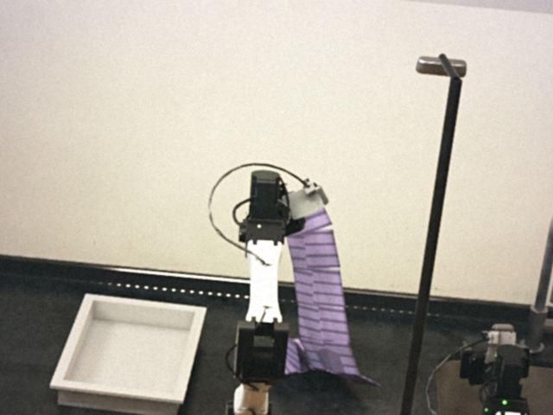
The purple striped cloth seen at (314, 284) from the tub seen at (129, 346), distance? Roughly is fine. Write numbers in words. forty-nine centimetres
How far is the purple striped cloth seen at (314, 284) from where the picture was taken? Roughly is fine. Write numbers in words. three hundred eleven centimetres
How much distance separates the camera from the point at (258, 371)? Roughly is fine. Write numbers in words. two hundred sixty-six centimetres
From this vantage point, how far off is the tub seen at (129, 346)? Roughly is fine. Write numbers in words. three hundred thirty-three centimetres
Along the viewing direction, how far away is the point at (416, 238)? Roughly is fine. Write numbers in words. three hundred forty-eight centimetres
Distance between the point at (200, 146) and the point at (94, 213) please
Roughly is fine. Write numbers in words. thirty-one centimetres
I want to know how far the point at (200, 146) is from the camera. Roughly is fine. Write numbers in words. three hundred forty centimetres
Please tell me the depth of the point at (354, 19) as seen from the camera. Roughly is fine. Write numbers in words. three hundred twenty-three centimetres
